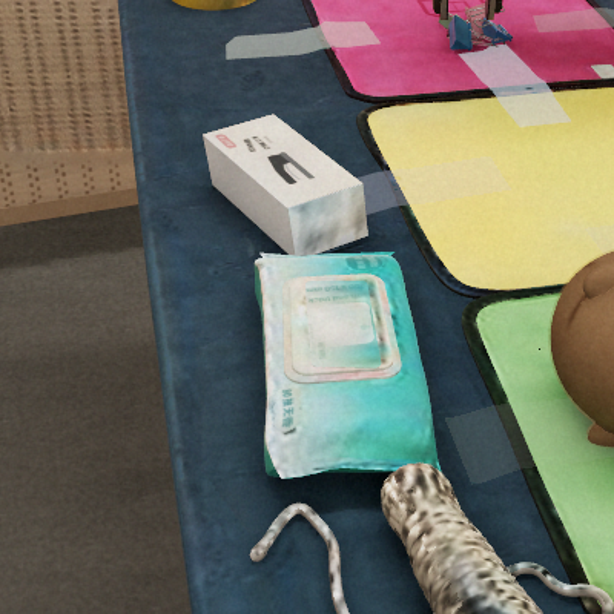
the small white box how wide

7.2 cm

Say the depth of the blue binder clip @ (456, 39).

109.4 cm

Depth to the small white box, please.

86.5 cm

